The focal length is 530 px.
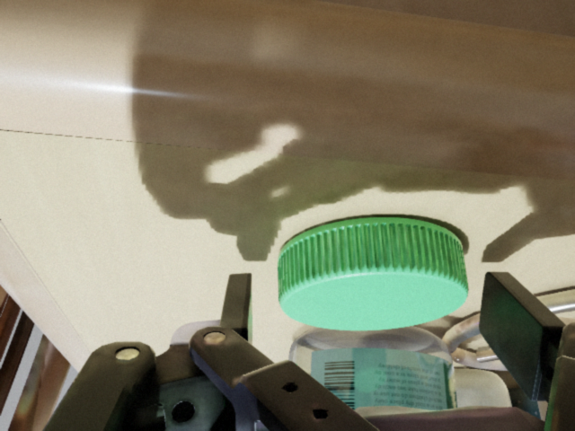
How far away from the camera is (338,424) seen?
0.277 ft

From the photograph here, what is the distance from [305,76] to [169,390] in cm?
7.2

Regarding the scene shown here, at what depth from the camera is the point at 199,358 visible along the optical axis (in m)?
0.113

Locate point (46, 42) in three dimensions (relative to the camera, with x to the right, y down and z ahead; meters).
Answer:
(-0.045, -0.033, 0.099)

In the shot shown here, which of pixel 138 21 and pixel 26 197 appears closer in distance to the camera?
pixel 138 21

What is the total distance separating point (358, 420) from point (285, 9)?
8.1 centimetres

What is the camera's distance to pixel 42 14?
0.325 feet

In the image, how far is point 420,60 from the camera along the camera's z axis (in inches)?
4.37

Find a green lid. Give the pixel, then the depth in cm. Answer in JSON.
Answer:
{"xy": [338, 260], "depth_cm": 14.6}

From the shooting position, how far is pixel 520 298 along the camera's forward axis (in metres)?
0.145

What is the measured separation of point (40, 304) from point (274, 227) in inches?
4.77

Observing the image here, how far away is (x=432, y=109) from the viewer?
113 millimetres

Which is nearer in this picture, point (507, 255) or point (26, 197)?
point (26, 197)

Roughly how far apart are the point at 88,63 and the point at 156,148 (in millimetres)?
25

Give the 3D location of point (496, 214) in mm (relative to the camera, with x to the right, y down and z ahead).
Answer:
(60, 0, 150)

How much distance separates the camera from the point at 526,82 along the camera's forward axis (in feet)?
0.375

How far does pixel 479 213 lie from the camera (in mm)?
149

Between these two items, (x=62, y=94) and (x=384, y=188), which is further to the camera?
(x=384, y=188)
